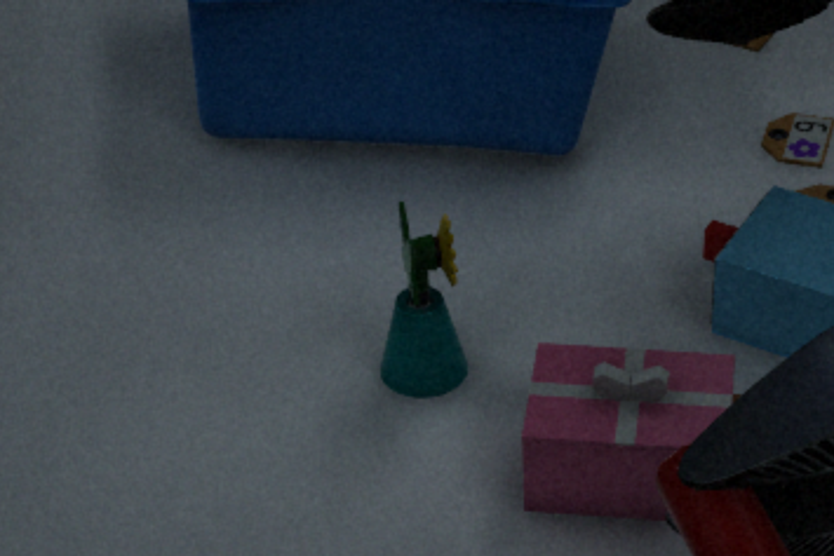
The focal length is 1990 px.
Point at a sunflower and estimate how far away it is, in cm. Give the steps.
Location: (419, 266)
Opposite edges: (401, 256), (453, 249)
Apparent size = √((453 − 401)² + (256 − 249)²) = 52 px
Physical size ≈ 2.8 cm
Depth = focal length × physical size ÷ apparent size = 1990 × 2.8 ÷ 52 = 107.2 cm
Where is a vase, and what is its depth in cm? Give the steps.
Location: (414, 364)
Opposite edges: (385, 342), (460, 342)
Apparent size = 460 − 385 = 75 px
Physical size ≈ 4.1 cm
Depth = focal length × physical size ÷ apparent size = 1990 × 4.1 ÷ 75 = 108.8 cm
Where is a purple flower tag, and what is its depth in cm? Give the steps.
Location: (804, 148)
Opposite edges: (764, 134), (829, 143)
Apparent size = √((829 − 764)² + (143 − 134)²) = 66 px
Physical size ≈ 4.2 cm
Depth = focal length × physical size ÷ apparent size = 1990 × 4.2 ÷ 66 = 126.6 cm
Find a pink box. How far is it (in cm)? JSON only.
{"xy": [673, 392], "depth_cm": 102.3}
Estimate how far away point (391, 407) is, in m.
1.10
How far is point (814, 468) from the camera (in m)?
0.50
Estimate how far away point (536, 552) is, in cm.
101.5
